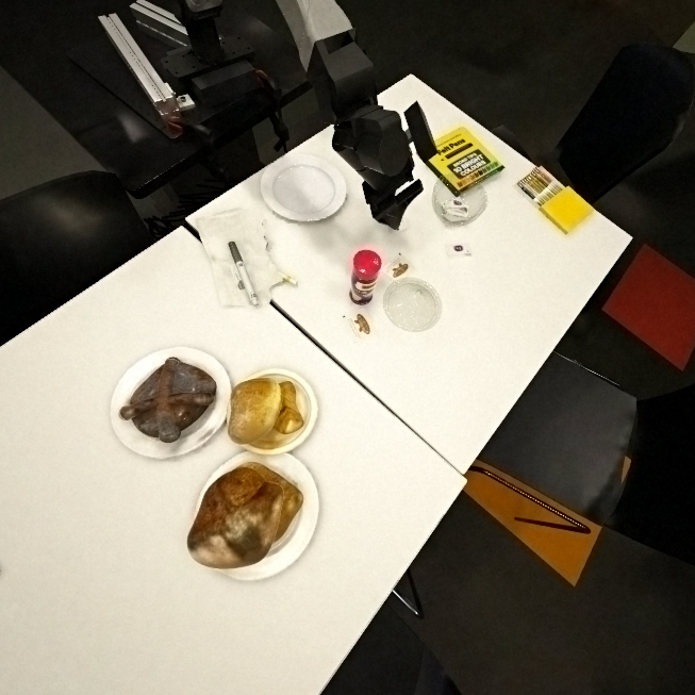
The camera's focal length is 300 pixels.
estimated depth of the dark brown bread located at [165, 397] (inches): 19.8
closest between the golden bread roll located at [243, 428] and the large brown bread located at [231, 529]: large brown bread
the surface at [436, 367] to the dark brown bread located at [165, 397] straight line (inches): 18.7
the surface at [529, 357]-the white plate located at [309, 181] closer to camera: surface at [529, 357]
